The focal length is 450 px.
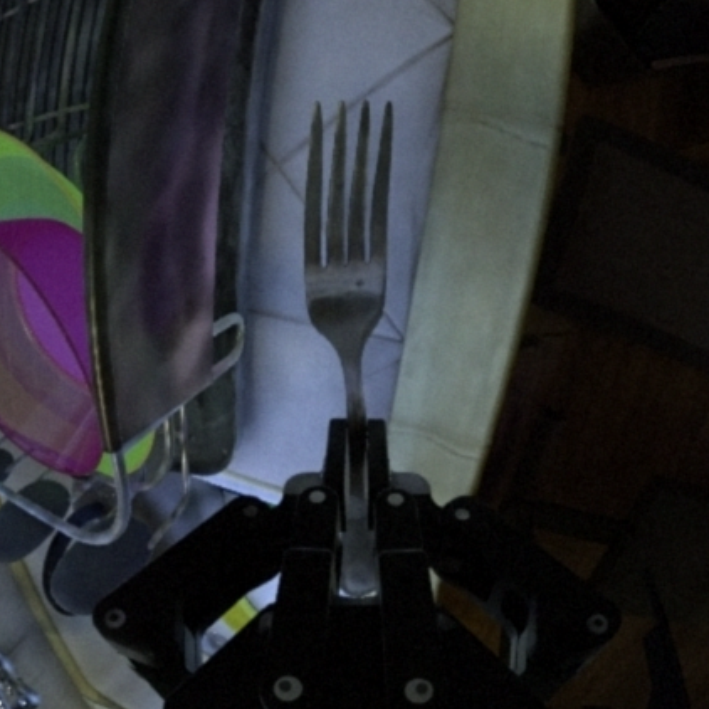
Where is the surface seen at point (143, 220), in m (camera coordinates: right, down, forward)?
(-0.064, -0.041, 0.122)

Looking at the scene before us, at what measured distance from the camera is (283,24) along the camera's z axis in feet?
0.610

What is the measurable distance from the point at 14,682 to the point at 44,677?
0.787 ft

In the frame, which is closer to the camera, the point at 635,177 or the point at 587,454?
the point at 635,177

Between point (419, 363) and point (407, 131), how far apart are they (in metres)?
0.112

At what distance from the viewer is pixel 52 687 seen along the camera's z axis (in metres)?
0.541

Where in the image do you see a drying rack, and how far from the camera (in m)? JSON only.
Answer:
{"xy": [81, 69], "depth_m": 0.190}

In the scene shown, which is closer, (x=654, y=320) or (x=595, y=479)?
(x=654, y=320)

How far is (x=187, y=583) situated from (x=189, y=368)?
0.284 ft

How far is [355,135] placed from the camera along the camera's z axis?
19.6 centimetres

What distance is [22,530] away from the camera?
0.172m

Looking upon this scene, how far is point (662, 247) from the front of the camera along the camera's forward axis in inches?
36.21

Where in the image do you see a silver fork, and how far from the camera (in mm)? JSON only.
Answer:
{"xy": [353, 318], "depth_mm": 152}

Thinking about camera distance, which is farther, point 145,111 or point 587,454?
point 587,454

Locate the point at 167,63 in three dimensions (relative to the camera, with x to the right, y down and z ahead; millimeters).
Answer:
(-57, -90, 110)

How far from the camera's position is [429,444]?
0.229 m

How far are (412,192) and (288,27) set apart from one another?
0.111 meters

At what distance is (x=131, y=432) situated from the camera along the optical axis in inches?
5.30

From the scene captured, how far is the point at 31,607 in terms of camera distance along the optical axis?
1.687ft
